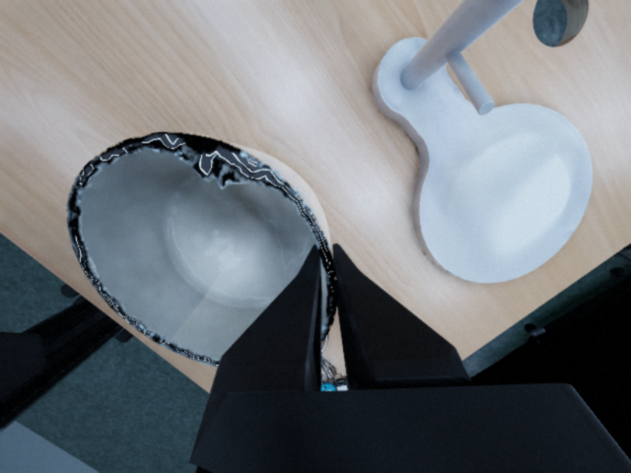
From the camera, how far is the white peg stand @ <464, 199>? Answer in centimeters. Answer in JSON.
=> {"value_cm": 21.8}
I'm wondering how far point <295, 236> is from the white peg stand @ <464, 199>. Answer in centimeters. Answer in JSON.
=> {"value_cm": 16.9}
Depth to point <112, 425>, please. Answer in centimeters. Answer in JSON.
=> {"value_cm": 102.2}
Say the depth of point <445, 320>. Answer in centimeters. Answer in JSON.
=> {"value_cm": 26.9}
